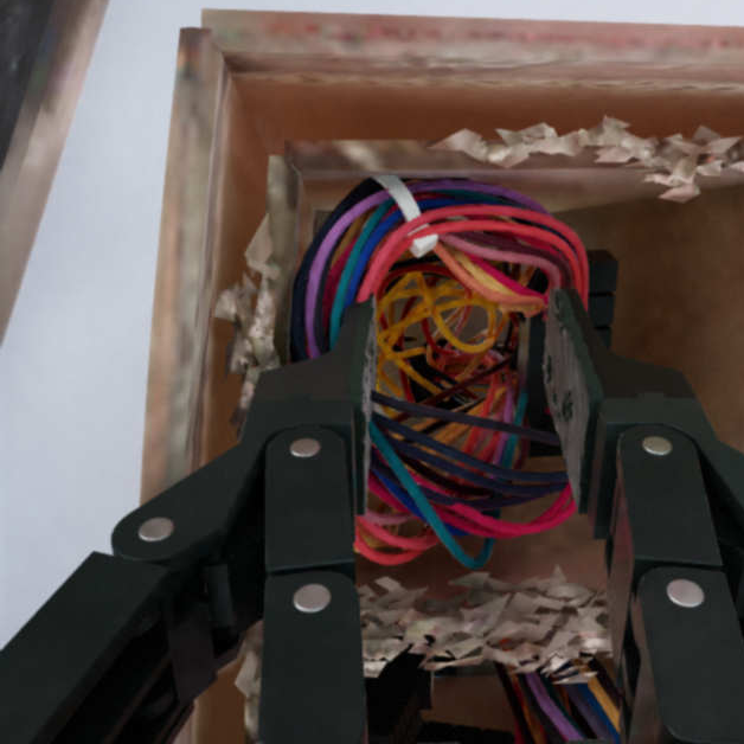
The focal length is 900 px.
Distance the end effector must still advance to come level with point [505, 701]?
About 1.5in
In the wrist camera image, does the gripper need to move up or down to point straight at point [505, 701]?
Down
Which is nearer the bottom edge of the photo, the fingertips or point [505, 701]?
Point [505, 701]
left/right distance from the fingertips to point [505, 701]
Right by 0.6in
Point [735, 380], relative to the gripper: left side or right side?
Right
